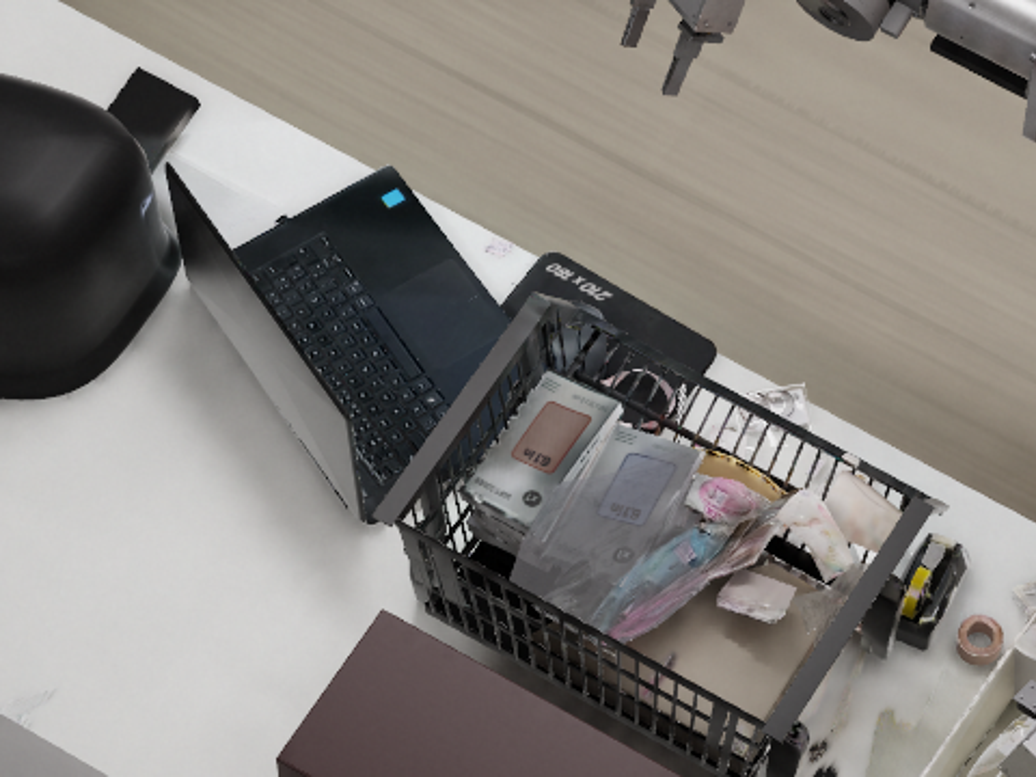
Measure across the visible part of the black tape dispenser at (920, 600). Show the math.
Actual span ≈ 11.3 cm
Edges: (902, 640), (951, 537)
Span in pixels = √((951 - 902)² + (640 - 537)²) = 114 px
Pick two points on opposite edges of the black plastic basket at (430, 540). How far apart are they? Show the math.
Actual span ≈ 44.3 cm
Edges: (435, 427), (843, 646)
Span in pixels = √((843 - 435)² + (646 - 427)²) = 463 px
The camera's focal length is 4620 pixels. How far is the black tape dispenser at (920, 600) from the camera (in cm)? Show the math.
Depth = focal length × actual span / span in pixels = 4620 × 11.3 / 114 = 457.9 cm
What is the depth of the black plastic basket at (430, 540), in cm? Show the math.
Depth = focal length × actual span / span in pixels = 4620 × 44.3 / 463 = 442.0 cm
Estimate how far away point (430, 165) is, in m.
6.14
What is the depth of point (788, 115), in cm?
618.9
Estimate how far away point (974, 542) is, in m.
4.61
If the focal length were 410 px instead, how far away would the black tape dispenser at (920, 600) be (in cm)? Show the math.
Depth = focal length × actual span / span in pixels = 410 × 11.3 / 114 = 40.6 cm
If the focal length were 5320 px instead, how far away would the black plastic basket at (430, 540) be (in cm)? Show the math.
Depth = focal length × actual span / span in pixels = 5320 × 44.3 / 463 = 509.0 cm
